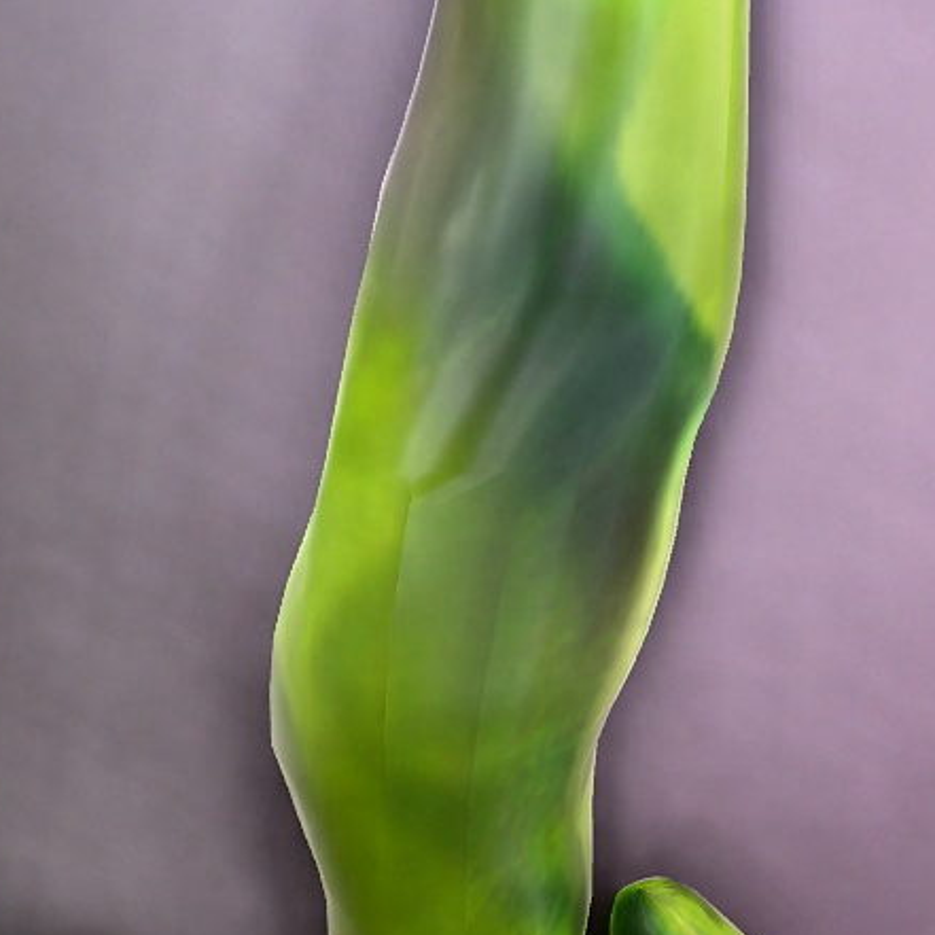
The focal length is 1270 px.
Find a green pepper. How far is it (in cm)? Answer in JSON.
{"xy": [598, 380], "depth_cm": 9.8}
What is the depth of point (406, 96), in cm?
11.4
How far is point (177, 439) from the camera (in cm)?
13.6
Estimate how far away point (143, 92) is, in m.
0.117
